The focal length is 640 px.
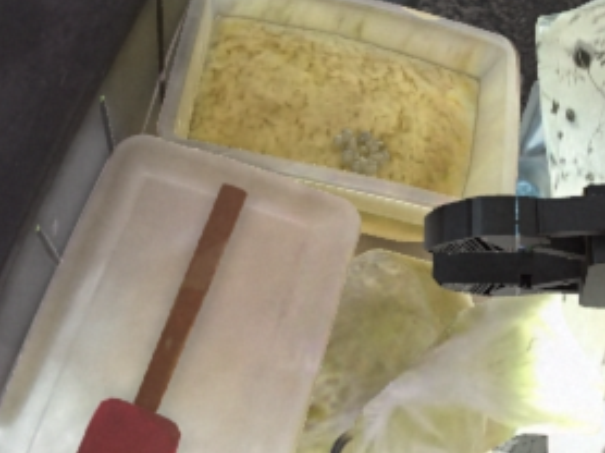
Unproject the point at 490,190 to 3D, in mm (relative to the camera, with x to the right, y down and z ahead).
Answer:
(166, -33, 551)

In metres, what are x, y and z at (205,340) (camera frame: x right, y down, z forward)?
(-0.065, 0.078, 0.427)

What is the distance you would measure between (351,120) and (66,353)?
331mm

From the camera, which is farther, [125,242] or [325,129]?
[325,129]

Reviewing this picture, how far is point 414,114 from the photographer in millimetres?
604

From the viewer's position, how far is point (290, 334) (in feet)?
1.442

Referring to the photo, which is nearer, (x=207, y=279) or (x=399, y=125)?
(x=207, y=279)

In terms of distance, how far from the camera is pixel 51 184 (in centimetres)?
36.1

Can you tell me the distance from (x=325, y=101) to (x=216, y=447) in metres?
0.329

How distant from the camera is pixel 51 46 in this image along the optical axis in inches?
15.22

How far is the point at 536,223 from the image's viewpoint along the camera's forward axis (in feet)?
1.209

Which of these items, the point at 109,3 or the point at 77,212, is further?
the point at 77,212

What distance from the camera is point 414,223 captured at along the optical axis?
0.598 m

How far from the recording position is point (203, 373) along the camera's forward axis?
1.372 feet

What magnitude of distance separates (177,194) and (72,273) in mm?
96

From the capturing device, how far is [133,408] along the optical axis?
15.49 inches

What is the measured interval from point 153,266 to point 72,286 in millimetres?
59
